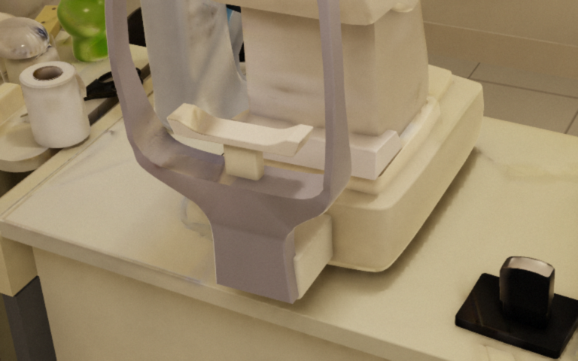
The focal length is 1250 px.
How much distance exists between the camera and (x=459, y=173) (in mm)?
1676

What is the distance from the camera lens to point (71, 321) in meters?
1.77

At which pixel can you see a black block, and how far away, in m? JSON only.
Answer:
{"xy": [533, 289], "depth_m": 1.361}

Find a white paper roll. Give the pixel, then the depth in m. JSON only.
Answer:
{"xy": [55, 114], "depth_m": 1.743}

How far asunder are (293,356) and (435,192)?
0.896 ft

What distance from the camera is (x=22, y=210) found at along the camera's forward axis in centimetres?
166.1

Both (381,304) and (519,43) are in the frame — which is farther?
(519,43)

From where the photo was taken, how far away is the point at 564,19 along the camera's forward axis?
11.290ft

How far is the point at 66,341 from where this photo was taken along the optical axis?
1.80 m

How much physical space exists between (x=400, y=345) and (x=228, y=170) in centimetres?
28.1

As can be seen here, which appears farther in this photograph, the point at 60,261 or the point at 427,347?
the point at 60,261

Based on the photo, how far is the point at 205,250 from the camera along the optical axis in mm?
1565

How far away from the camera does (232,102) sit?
5.894 ft

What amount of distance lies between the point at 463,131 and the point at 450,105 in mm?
37

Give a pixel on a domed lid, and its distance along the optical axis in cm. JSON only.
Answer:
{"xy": [16, 34], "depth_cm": 185.3}

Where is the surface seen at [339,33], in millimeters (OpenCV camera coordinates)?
(47, -136, 1158)

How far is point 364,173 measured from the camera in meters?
1.42

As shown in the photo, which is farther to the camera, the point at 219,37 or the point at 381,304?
the point at 219,37

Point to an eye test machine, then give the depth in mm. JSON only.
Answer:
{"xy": [306, 198], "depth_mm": 1269}

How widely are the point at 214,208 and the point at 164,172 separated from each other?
0.07 meters

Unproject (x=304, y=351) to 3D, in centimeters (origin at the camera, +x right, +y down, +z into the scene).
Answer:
(1.9, 21.4, 156.2)
